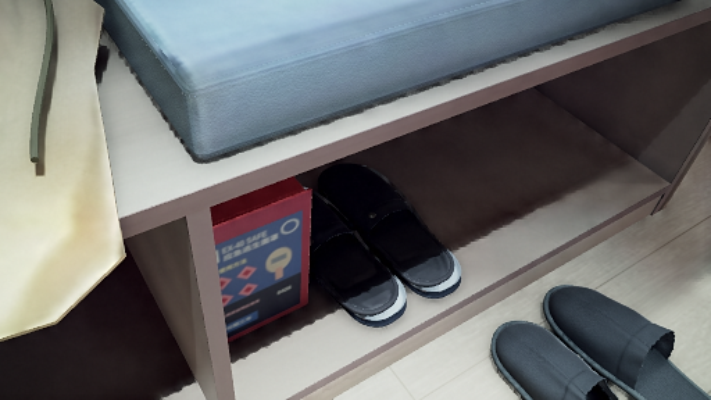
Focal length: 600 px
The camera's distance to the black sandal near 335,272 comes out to 77.3 cm.
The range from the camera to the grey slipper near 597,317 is 79.3 cm.
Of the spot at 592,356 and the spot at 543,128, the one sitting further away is the spot at 543,128.
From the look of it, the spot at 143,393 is 65.4 cm from the camera.
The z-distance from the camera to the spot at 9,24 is 45.2 cm.
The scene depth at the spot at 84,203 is 36.7 cm.
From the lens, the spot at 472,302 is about 81.1 cm away.
